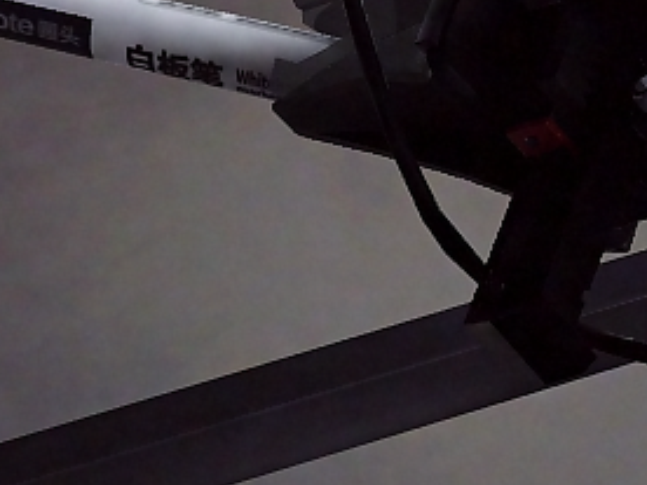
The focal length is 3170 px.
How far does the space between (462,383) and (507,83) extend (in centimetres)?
58.1

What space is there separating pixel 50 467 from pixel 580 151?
1.884ft

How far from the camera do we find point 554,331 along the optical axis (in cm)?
54.4

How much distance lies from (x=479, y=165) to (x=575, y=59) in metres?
0.06

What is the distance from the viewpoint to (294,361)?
1.14 metres

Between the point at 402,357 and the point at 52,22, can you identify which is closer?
the point at 52,22

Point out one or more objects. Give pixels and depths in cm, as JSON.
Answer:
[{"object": "marker pen", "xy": [26, 5], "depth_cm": 65.6}]

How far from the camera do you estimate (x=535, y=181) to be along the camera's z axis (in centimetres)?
56.5

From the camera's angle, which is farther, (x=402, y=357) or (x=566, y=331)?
(x=402, y=357)

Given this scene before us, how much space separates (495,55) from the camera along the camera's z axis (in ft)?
1.88

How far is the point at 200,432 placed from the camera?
1.12 m

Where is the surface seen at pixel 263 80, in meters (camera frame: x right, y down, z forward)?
(-0.012, -0.033, 0.644)

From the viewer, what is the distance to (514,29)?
0.58m

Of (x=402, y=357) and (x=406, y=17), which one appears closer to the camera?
(x=406, y=17)

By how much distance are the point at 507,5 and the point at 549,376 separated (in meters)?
0.07

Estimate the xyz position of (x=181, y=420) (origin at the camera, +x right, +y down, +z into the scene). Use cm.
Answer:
(-5.0, 6.3, 112.4)

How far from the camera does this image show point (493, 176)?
0.62m

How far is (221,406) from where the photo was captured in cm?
112.6
